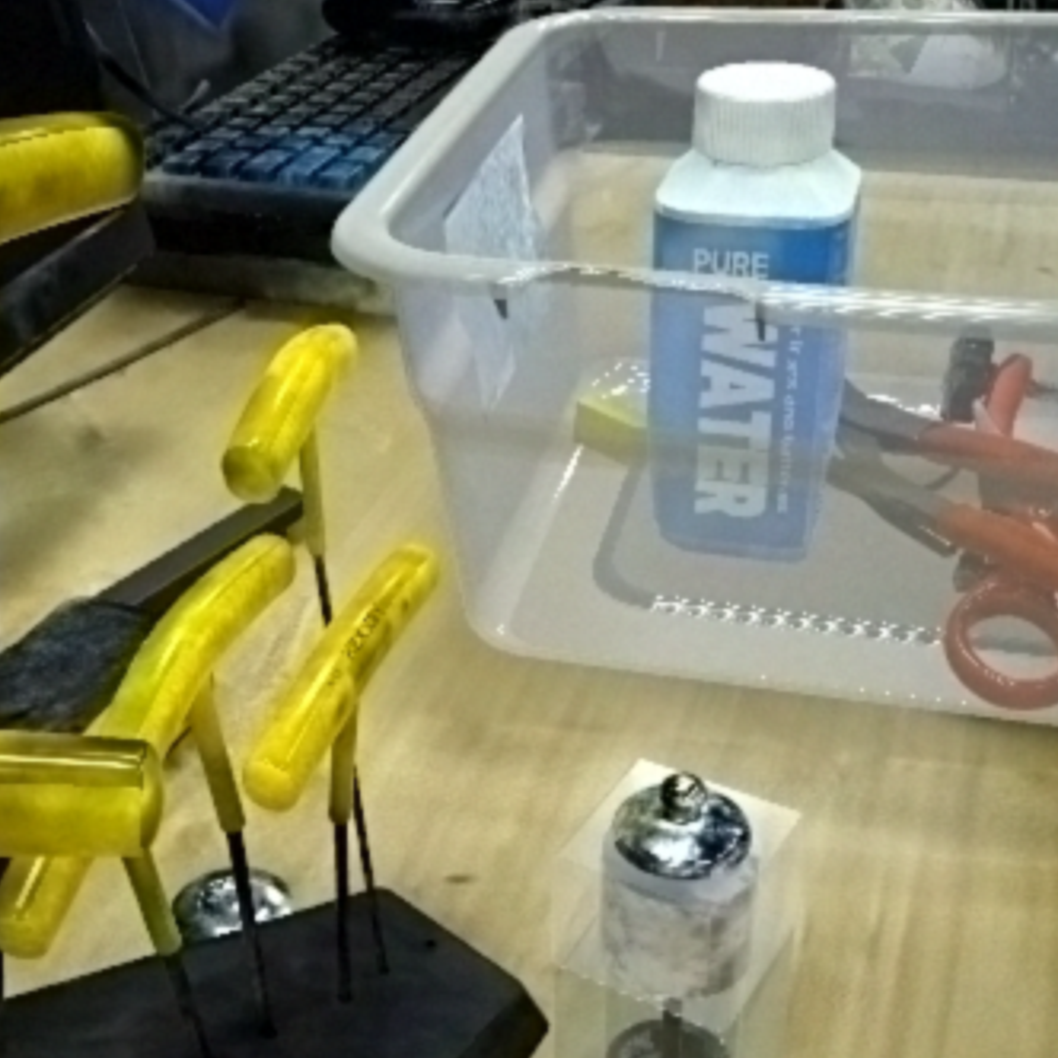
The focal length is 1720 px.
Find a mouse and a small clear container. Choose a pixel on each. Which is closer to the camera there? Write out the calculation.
Mouse: pixel (454, 14), depth ≈ 86.4 cm
Small clear container: pixel (712, 916), depth ≈ 31.0 cm
Comparison: 31.0 < 86.4
Answer: small clear container
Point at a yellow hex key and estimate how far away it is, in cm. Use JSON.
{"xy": [183, 658], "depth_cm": 30.4}
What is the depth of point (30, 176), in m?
0.235
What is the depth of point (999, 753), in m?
0.471
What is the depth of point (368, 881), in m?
0.377
